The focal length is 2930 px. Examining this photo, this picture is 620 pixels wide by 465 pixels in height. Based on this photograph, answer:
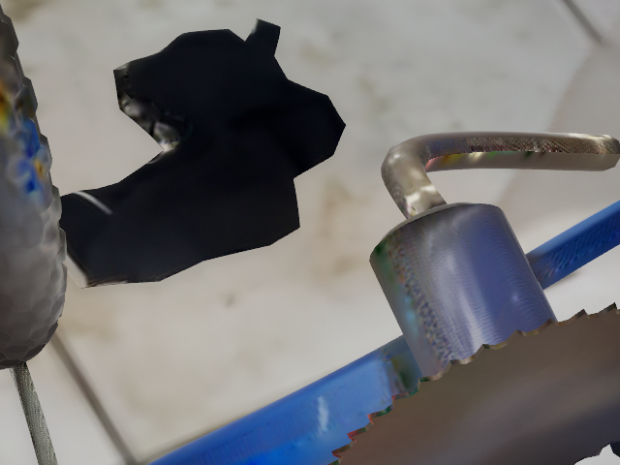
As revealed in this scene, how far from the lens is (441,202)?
1203 millimetres

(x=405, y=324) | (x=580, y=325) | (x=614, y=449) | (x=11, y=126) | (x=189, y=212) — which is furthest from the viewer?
(x=189, y=212)

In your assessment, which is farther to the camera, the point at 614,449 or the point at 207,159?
the point at 207,159

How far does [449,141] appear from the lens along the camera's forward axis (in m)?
1.25

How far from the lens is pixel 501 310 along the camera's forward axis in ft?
3.83

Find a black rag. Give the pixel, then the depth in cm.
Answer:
(201, 91), 191.6 cm

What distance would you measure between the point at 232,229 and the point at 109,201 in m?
0.08

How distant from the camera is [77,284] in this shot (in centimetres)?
182.6

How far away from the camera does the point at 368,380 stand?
1.19m

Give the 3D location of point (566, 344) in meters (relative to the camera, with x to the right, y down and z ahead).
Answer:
(0.098, 0.043, 1.125)

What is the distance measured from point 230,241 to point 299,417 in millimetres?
650

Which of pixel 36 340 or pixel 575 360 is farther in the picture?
pixel 36 340

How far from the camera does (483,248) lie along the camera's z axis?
3.871 ft

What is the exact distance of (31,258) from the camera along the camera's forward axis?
1.35 metres

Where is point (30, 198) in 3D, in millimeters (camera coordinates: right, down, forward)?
(-127, -16, 1328)

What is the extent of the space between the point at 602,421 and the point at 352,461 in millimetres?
128

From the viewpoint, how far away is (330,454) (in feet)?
3.95

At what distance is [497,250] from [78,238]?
0.70 metres

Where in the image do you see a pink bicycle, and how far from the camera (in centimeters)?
(5,300), 137.4 centimeters
